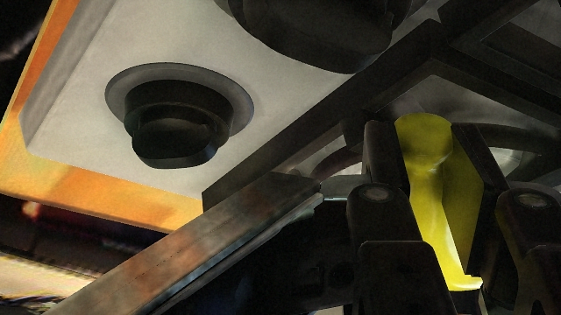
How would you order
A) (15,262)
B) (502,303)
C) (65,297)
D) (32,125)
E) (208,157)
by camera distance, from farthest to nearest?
1. (65,297)
2. (15,262)
3. (32,125)
4. (208,157)
5. (502,303)

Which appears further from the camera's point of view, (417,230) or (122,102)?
(122,102)

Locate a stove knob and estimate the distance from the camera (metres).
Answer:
(170, 122), 0.205 metres

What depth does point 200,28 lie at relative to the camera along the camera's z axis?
0.183m

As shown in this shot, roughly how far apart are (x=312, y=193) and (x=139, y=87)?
0.325 ft

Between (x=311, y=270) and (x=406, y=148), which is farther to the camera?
(x=406, y=148)

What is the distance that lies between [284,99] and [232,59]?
26 millimetres

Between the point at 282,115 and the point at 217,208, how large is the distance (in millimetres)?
111

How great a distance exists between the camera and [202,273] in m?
0.101

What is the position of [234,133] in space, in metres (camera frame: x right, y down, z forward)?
(-0.016, -0.008, 0.231)

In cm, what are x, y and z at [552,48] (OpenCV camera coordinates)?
(7.4, -3.0, 18.2)

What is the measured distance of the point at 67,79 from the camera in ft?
0.684

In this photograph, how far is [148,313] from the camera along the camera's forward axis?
93mm

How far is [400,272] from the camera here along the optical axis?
10.0 centimetres

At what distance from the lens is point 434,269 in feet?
0.324

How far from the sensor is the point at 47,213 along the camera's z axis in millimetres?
709

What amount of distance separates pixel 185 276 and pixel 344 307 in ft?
0.148

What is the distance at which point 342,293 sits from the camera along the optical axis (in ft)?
0.421
